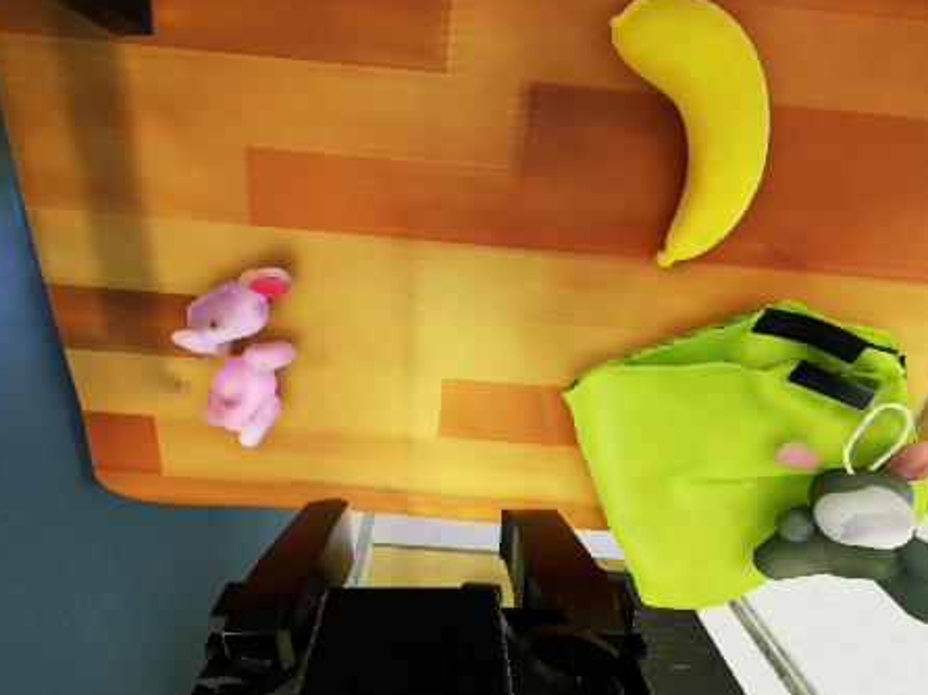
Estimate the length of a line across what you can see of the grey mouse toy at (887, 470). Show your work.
Real size ≈ 7.4 cm
Edges: (857, 578), (906, 408)
Size in the image = √((906 − 857)² + (578 − 408)²) = 177 px
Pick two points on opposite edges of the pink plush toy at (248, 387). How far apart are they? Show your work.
Real size ≈ 3.9 cm
Edges: (233, 430), (264, 343)
Size in the image = √((264 − 233)² + (430 − 343)²) = 92 px
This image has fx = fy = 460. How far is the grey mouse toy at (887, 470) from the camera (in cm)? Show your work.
Distance = focal length × real size ÷ size in the image = 460 × 7.4 ÷ 177 = 19.2 cm
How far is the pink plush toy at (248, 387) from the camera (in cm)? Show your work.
Distance = focal length × real size ÷ size in the image = 460 × 3.9 ÷ 92 = 19.5 cm
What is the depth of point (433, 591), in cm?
7.3
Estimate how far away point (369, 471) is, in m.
0.223
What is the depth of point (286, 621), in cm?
10.0
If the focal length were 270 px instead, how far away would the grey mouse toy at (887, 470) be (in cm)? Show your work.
Distance = focal length × real size ÷ size in the image = 270 × 7.4 ÷ 177 = 11.3 cm
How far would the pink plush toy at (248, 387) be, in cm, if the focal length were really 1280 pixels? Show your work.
Distance = focal length × real size ÷ size in the image = 1280 × 3.9 ÷ 92 = 54.3 cm
